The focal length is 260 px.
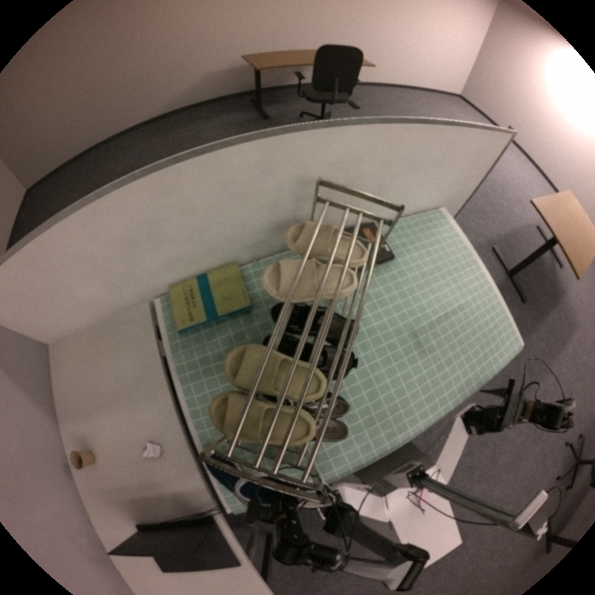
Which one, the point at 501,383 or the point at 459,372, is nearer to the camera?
the point at 459,372

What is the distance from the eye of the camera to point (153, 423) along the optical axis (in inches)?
28.23

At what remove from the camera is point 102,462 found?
0.629 meters

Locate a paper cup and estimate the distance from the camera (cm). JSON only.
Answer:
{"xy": [82, 456], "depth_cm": 56.1}

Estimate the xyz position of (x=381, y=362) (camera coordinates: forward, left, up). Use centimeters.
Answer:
(81.9, -28.4, -22.1)

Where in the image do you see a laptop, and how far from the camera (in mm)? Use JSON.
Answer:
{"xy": [202, 538], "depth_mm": 475}

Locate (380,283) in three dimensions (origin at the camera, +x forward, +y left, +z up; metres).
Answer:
(0.931, -0.311, 0.051)

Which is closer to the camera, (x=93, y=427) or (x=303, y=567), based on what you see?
(x=93, y=427)

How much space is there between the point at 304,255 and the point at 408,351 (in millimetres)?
540

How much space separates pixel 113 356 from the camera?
79.2cm

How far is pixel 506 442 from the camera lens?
1.334 meters

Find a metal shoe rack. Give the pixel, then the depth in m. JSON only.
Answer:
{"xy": [287, 311], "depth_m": 0.646}

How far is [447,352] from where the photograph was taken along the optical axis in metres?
0.837

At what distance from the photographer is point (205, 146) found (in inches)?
18.00

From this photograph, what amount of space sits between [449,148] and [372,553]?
2299 mm

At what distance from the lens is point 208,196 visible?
0.593 m

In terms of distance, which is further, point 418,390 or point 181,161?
point 418,390

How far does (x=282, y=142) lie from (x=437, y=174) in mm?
708

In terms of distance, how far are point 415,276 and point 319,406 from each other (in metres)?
0.662

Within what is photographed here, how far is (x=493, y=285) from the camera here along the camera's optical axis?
96.1 cm
